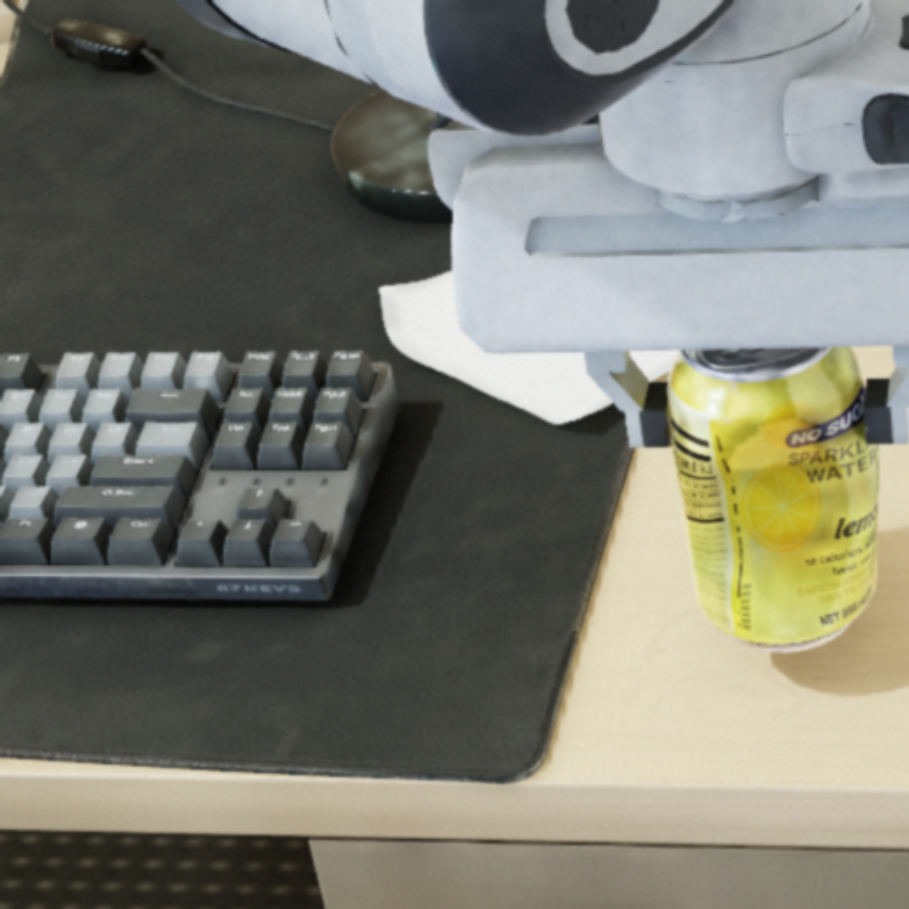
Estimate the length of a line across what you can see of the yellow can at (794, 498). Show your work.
Actual size ≈ 7.1 cm
Endpoints: (680, 501), (878, 497)
Size in pixels = √((878 − 680)² + (501 − 497)²) = 198 px
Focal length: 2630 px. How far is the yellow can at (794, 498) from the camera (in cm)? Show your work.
Depth = focal length × actual size ÷ size in pixels = 2630 × 7.1 ÷ 198 = 94.3 cm
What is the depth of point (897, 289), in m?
0.85
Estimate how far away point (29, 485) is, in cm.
107.1
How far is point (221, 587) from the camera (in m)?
1.03
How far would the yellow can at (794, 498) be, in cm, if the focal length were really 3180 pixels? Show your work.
Depth = focal length × actual size ÷ size in pixels = 3180 × 7.1 ÷ 198 = 114.0 cm
